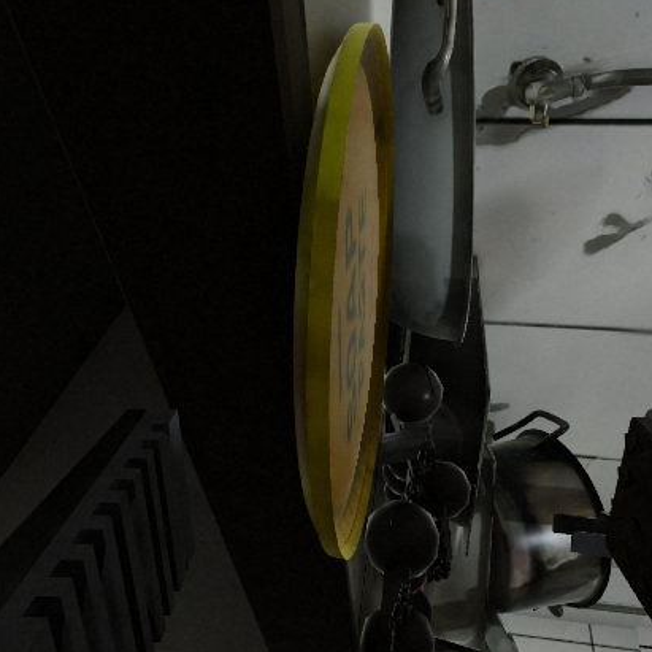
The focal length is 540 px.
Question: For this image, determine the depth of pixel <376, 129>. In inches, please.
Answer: 6.5 in

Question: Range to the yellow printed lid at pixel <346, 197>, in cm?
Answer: 11.1 cm

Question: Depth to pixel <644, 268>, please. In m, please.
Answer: 0.760 m

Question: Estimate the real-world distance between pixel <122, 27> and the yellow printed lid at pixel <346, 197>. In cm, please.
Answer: 4.8 cm

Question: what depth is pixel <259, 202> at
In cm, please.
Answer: 9.5 cm

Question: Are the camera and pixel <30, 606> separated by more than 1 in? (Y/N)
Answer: Y

